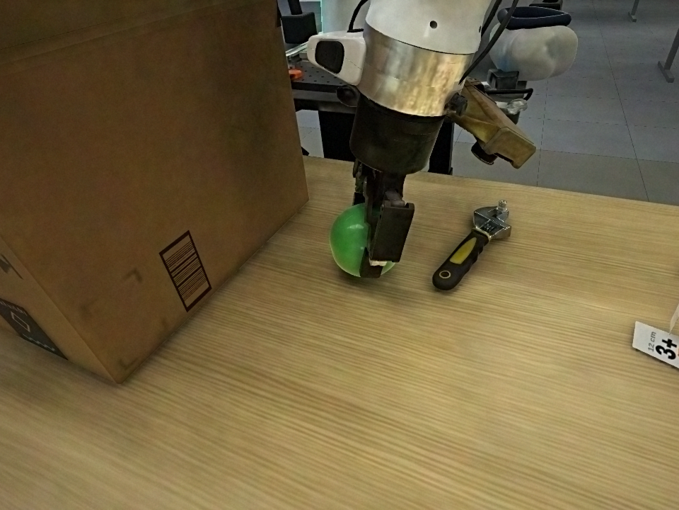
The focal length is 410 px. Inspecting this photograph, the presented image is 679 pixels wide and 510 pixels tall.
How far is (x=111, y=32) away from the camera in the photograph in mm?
297

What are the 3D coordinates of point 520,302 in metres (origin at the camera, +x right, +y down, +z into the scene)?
(0.182, 0.048, 0.398)

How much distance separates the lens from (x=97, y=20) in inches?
11.20

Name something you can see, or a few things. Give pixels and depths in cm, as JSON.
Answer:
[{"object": "adjustable wrench", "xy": [455, 271], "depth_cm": 41.9}]

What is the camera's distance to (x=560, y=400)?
1.031ft

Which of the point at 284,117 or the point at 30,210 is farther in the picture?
the point at 284,117

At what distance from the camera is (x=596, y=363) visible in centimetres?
33.6

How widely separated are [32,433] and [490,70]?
28.63 inches

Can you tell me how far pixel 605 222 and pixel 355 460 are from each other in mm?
413

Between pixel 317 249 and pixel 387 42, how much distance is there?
0.27 meters

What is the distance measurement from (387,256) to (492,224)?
19.7 centimetres

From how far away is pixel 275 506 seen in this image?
11.03 inches

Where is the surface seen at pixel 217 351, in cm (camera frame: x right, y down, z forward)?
(-11.4, 9.1, 39.1)

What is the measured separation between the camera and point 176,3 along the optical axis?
334 mm

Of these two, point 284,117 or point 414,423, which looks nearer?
point 414,423

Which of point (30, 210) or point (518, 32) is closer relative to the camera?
point (30, 210)

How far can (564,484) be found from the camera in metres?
0.27

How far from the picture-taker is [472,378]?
338 mm
